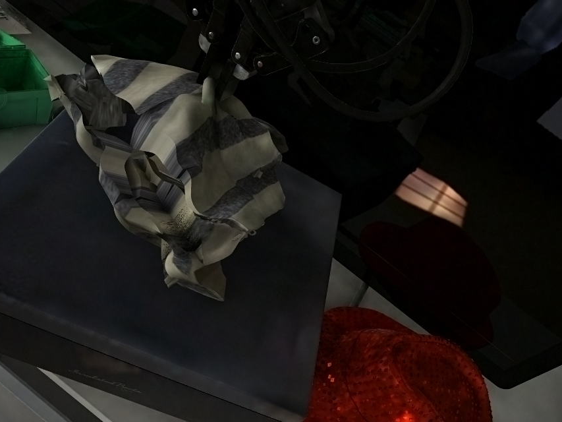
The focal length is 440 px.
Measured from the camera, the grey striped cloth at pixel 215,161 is 13.7 inches away.
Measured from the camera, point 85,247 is 13.9 inches away.
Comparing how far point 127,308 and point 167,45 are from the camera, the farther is point 167,45.
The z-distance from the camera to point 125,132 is 17.2 inches.
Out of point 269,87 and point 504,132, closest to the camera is point 504,132.
